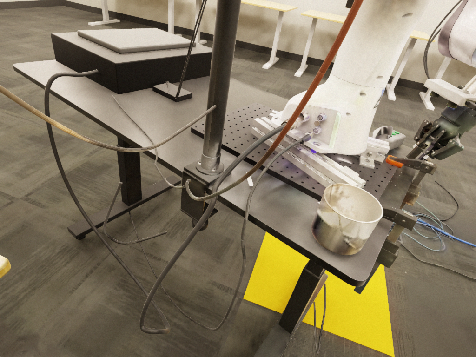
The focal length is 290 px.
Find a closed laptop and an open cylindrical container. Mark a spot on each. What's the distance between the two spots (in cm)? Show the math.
Closed laptop: at (118, 43), depth ≈ 89.6 cm
Open cylindrical container: at (350, 214), depth ≈ 51.7 cm
Offset across the image ≈ 74.8 cm
Depth offset = 89.6 − 51.7 = 37.9 cm
Straight-line distance = √(offset across the image² + depth offset²) = √(74.8² + 37.9²) = 83.9 cm
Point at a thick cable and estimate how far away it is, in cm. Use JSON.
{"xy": [83, 137], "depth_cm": 29.5}
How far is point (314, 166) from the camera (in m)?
0.60
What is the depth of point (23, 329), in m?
0.99
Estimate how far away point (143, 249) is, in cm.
127.2
